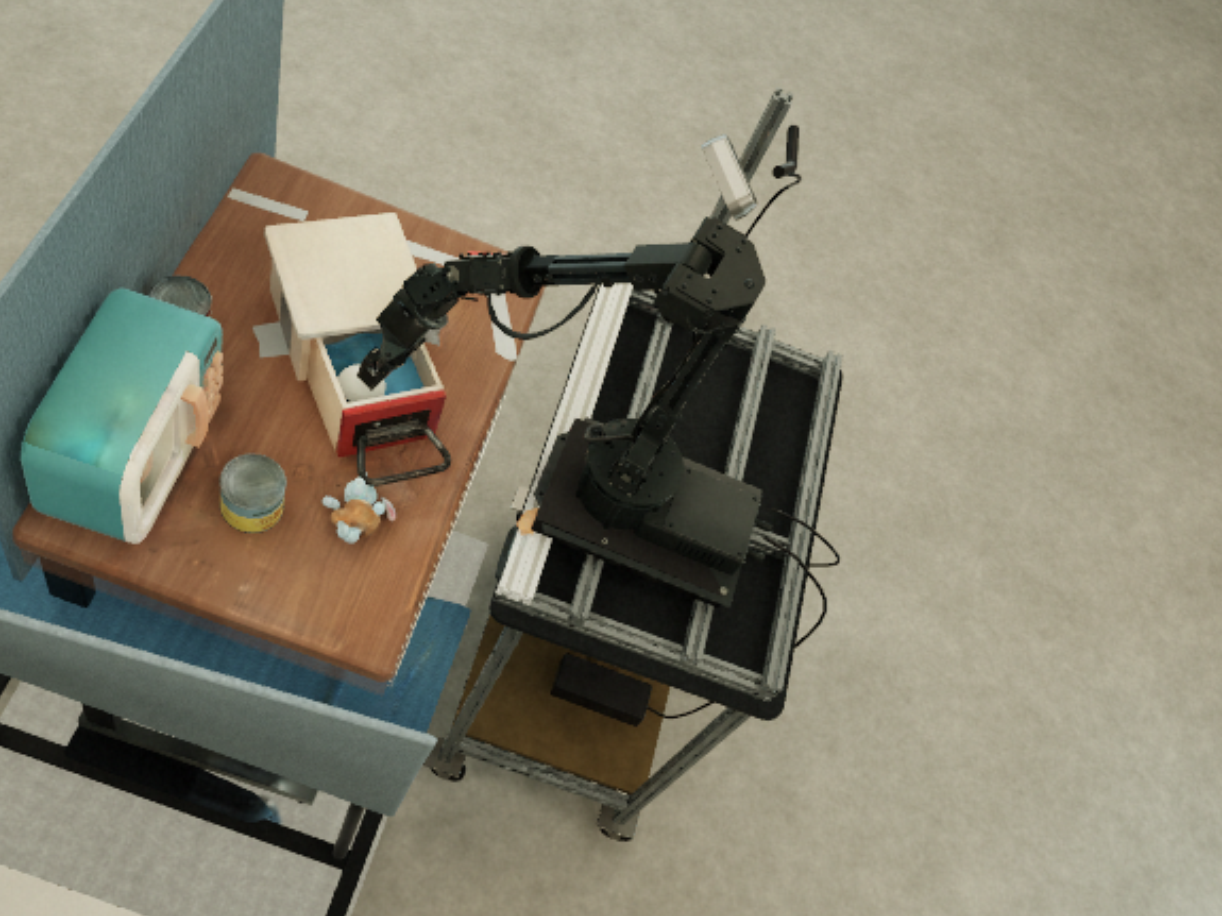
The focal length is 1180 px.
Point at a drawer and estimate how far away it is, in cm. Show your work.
Position in the image: (400, 411)
Edge pixels: (323, 417), (443, 391)
Size in pixels = sqrt((443 - 323)^2 + (417 - 391)^2) = 123 px
Actual size ≈ 13.6 cm
Depth = focal length * actual size / size in pixels = 1180 * 13.6 / 123 = 130.5 cm
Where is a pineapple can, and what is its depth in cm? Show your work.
Position in the image: (262, 506)
Edge pixels: (252, 454), (252, 533)
Size in pixels = 533 - 454 = 79 px
Actual size ≈ 8.0 cm
Depth = focal length * actual size / size in pixels = 1180 * 8.0 / 79 = 119.5 cm
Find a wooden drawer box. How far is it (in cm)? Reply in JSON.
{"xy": [336, 290], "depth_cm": 126.4}
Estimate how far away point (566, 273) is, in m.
1.067
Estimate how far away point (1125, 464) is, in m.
2.492
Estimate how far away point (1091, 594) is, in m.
2.301
